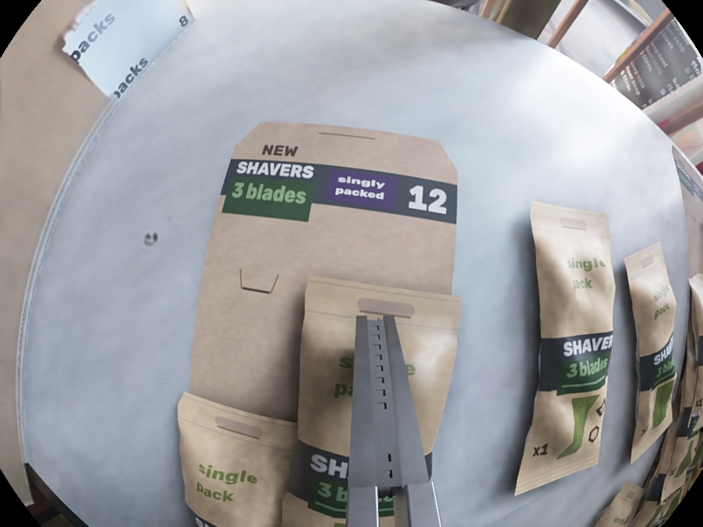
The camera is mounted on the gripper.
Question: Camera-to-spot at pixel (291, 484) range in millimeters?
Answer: 87 millimeters

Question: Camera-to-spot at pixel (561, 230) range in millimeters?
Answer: 116 millimeters

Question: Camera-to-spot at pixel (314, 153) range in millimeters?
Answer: 128 millimeters

